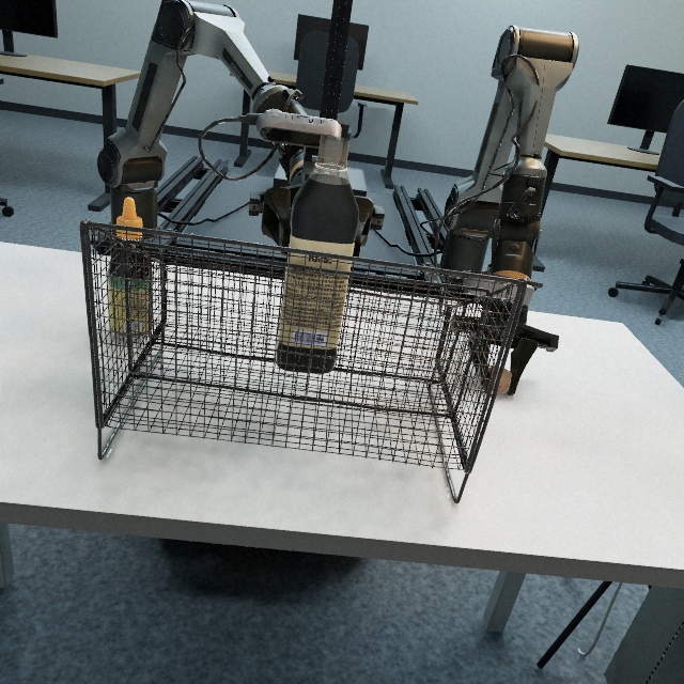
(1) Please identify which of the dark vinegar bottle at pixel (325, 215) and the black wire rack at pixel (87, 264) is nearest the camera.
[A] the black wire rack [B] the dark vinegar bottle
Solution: [A] the black wire rack
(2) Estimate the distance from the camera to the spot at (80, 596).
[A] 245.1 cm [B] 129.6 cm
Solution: [B] 129.6 cm
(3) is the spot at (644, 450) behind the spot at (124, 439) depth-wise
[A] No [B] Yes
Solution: [B] Yes
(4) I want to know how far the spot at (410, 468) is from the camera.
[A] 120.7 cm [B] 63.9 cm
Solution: [B] 63.9 cm
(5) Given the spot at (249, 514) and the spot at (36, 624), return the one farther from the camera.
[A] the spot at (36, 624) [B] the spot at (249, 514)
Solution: [A] the spot at (36, 624)
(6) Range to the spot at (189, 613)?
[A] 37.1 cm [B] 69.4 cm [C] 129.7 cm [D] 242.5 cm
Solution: [C] 129.7 cm
